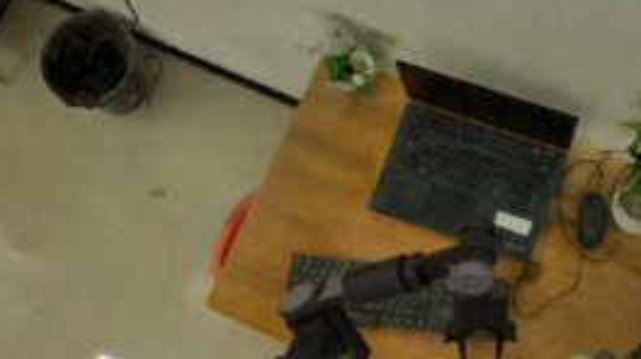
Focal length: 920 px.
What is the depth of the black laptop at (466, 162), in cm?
180.7
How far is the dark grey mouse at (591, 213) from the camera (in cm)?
180.8
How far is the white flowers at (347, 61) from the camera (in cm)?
176.2
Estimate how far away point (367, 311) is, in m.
1.806
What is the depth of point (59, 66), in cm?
245.8
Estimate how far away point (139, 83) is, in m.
2.597
